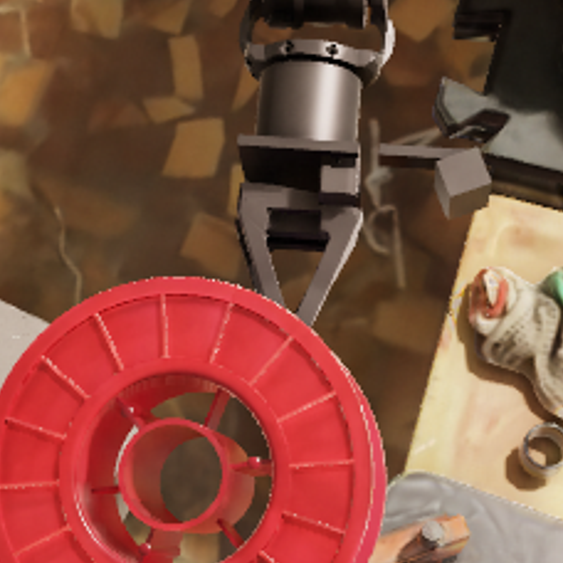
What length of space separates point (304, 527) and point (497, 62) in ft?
2.11

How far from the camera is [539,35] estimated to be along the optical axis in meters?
1.55

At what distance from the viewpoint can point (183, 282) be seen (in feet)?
3.30

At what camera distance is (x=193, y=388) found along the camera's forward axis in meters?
1.08

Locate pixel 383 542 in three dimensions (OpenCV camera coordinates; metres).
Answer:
(0.066, 0.168, 1.297)

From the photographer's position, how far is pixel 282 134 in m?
1.10

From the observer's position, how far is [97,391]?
100.4 cm

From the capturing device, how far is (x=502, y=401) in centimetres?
141.3

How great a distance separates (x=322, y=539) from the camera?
3.225 ft

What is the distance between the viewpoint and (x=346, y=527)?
980mm

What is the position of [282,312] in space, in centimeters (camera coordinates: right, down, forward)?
(0.1, 1.5, 99.9)

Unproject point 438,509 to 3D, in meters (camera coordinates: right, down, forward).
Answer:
(0.105, 0.152, 1.343)

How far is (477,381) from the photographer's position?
55.80 inches
